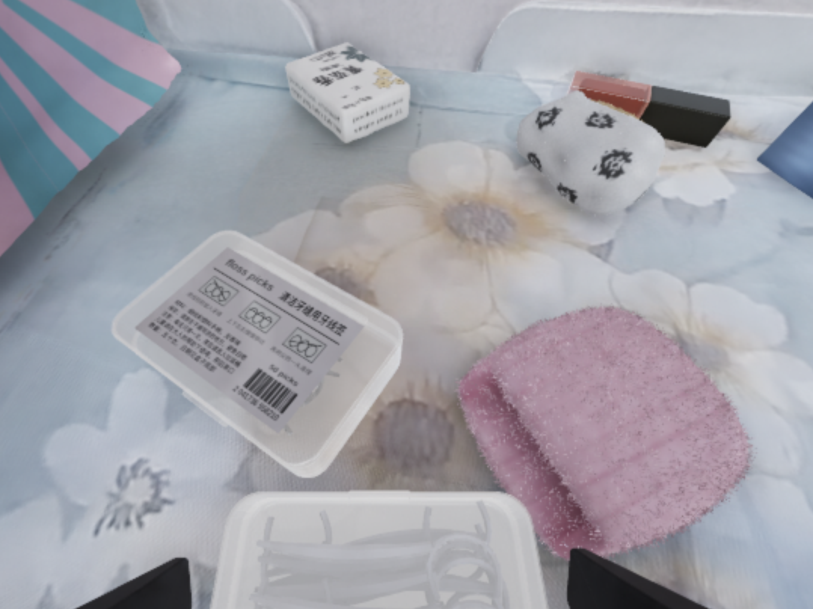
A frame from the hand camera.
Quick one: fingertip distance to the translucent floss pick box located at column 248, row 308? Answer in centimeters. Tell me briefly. Estimated at 9.0 cm.
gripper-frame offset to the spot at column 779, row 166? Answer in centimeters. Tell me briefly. The fingertips need to go 20.6 cm right, 12.8 cm up and 12.3 cm forward.
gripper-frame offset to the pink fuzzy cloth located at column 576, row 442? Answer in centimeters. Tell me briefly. 5.4 cm right, 2.6 cm up and 1.7 cm forward, gripper frame.
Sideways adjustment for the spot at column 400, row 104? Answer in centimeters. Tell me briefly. About 1.1 cm right, I think.
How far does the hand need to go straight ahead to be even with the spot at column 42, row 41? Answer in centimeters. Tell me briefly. Approx. 9.5 cm.
